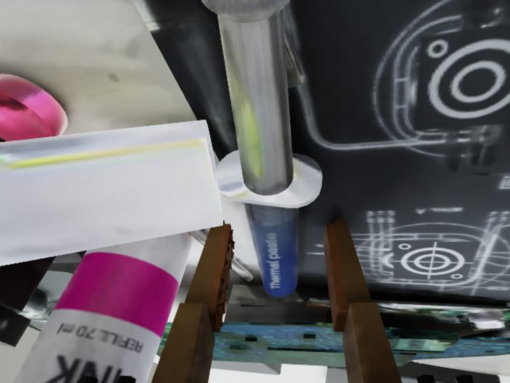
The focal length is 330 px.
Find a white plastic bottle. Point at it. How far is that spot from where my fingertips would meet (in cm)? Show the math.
Where the fingertips would meet: at (279, 234), depth ≈ 12.4 cm
White plastic bottle: at (45, 218), depth ≈ 7.1 cm
Forward = object depth − fingertip depth = 7.1 − 12.4 = -5.3 cm
Right of the fingertips ≈ -4.9 cm
Down from the fingertips ≈ -1.0 cm
Straight-line distance = √(forward² + right² + down²) = √((-5.3)² + (-4.9)² + (-1.0)²) = 7.3 cm
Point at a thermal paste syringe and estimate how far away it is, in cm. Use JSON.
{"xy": [268, 132], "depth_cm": 7.2}
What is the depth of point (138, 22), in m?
0.08
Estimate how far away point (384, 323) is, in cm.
18.1
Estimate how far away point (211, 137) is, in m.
0.10
